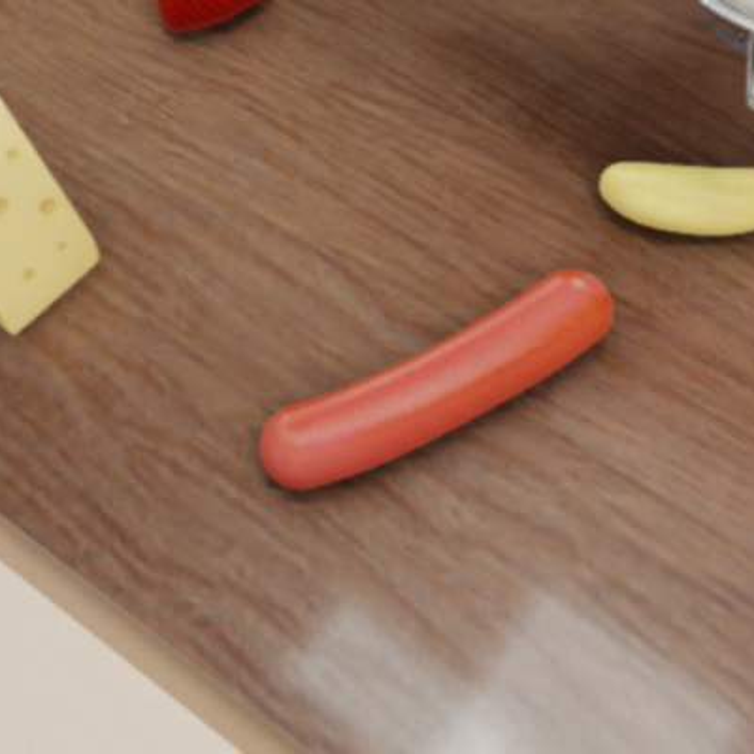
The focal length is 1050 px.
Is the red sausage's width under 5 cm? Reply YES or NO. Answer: YES
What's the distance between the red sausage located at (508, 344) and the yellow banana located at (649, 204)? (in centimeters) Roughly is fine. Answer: About 7 cm.
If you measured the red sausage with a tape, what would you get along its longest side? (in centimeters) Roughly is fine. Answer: About 11 cm, I think.
